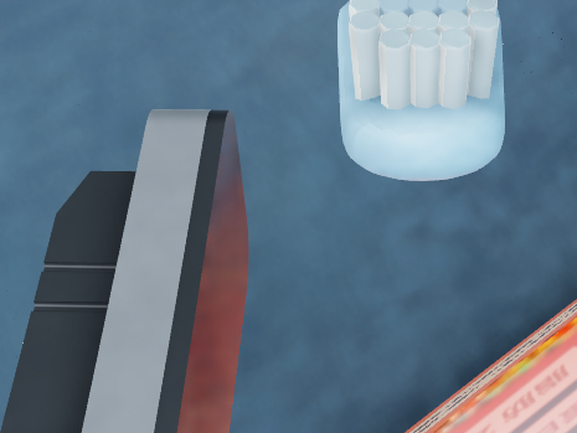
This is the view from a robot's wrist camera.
Prompt: How much greater is the camera distance to the surface at column 487, row 254 than to the toothbrush located at column 392, row 111 in cm? Return JSON.
Response: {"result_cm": 25.9}

Prompt: how far away is the surface at column 97, row 40 from the camera in this shot
Report lengths in cm. Return JSON.
Response: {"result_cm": 40.4}

Prompt: Can you tell if the surface at column 154, row 225 is closer to the camera than the surface at column 412, row 217? Return JSON.
Response: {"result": true}

Prompt: Checking: how far is the surface at column 566, row 318 from my camera right now in cm? Return JSON.
Response: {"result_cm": 35.4}

Prompt: the camera and the surface at column 101, row 78 more than 69 cm apart? Return JSON.
Response: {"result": false}

